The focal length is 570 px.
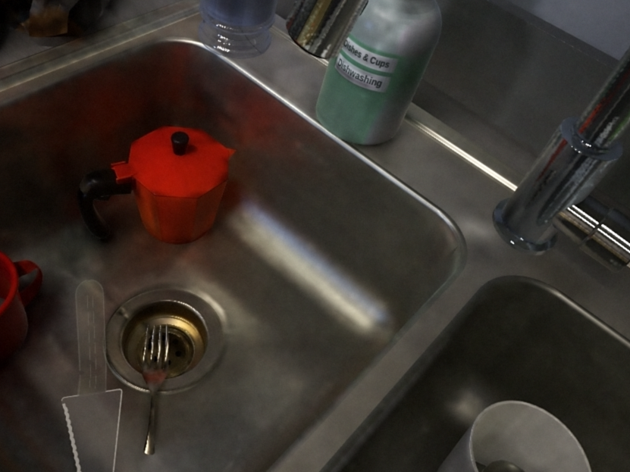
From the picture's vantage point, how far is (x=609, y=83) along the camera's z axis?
1.212 ft

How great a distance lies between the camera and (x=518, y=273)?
1.501 ft

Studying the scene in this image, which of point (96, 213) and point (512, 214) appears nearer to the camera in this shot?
point (512, 214)

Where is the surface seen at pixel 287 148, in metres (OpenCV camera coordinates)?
(-0.028, -0.086, 0.565)

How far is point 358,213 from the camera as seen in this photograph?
55.0cm

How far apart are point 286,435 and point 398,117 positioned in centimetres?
30.0

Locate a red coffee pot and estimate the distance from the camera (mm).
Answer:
(167, 167), 560 mm

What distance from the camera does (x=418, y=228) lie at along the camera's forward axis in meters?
0.509

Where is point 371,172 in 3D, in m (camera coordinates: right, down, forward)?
(0.049, -0.056, 0.511)

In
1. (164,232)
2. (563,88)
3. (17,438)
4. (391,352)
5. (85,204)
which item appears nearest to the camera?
(391,352)

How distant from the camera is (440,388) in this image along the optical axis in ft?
1.854

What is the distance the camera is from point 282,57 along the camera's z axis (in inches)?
22.77

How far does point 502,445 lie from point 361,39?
366 mm

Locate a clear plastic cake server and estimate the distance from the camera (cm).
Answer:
[99,404], 48.7 cm

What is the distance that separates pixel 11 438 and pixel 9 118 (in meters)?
0.269

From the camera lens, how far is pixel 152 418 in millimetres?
498

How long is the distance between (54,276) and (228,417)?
229 mm

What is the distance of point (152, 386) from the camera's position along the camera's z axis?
20.38 inches

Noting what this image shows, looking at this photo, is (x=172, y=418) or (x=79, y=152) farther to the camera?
(x=79, y=152)
